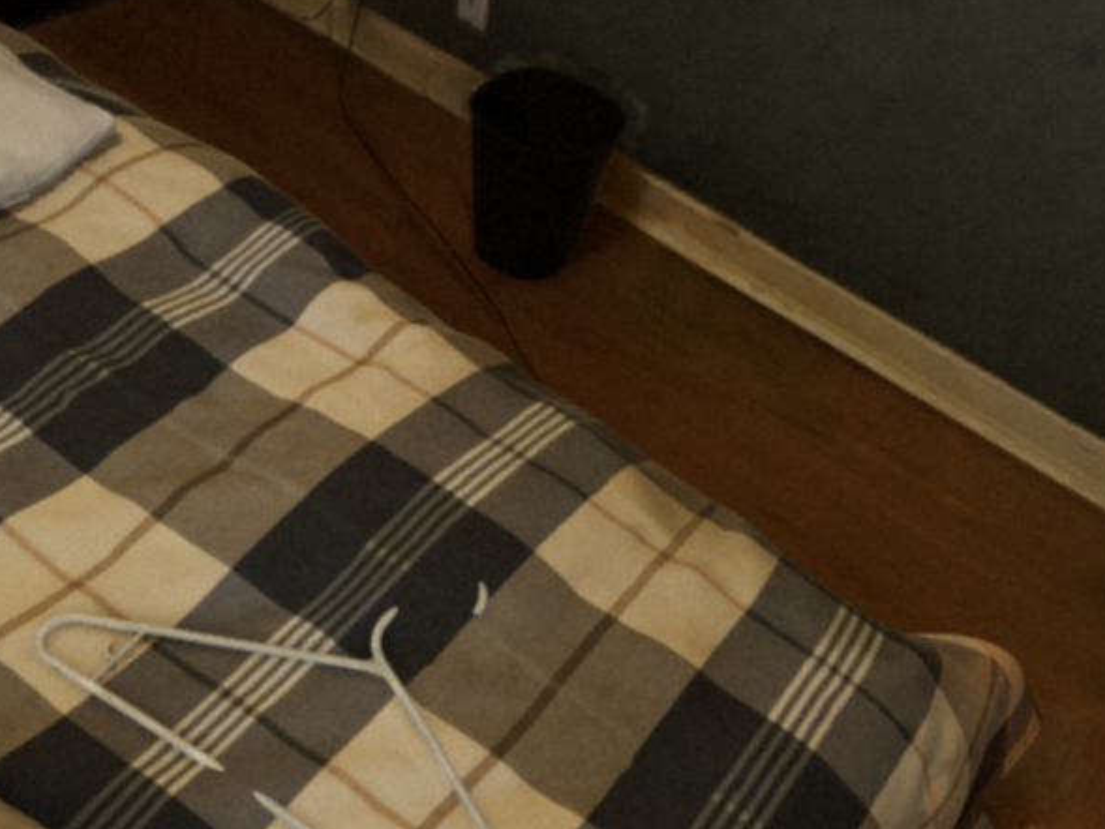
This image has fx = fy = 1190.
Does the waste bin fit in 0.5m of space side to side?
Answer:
Yes
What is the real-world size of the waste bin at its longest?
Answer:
I make the waste bin about 0.3m.
